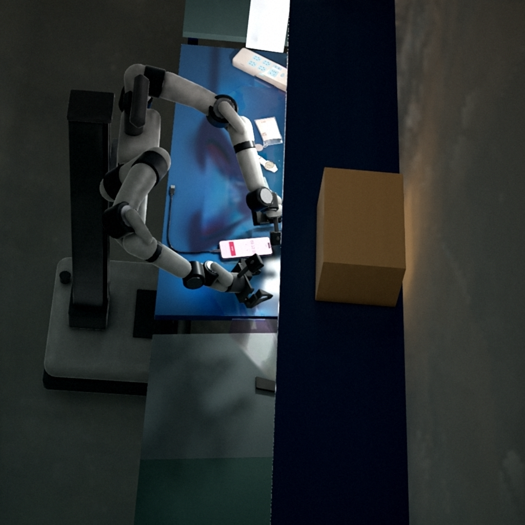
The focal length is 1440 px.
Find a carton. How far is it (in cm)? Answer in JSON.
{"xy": [355, 200], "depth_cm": 357.7}
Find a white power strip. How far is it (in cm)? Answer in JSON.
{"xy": [272, 78], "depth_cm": 487.1}
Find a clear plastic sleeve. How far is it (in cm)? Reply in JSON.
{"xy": [271, 135], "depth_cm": 473.5}
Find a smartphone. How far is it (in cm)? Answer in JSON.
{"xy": [242, 246], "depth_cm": 445.7}
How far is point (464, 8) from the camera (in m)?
3.069
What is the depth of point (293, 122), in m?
3.932
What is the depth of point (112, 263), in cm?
506.9
